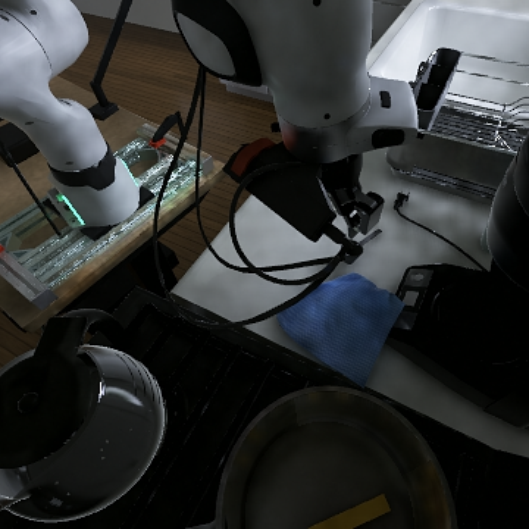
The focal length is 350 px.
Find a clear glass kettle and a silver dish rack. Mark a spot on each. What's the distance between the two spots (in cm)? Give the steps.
Clear glass kettle: pixel (52, 420), depth: about 29.1 cm
Silver dish rack: pixel (485, 159), depth: about 59.4 cm
Gap in the image plane: about 60.5 cm
Depth gap = 59.4 - 29.1 = 30.3 cm
Straight-line distance = sqrt(gap in the image plane^2 + depth gap^2) = sqrt(60.5^2 + 30.3^2) = 67.7 cm
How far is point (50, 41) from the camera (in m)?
0.537
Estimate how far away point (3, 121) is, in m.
1.093
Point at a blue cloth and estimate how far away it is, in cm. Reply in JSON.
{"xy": [331, 325], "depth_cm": 50.9}
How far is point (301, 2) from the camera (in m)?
0.218
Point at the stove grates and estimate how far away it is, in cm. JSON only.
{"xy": [260, 365], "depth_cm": 47.6}
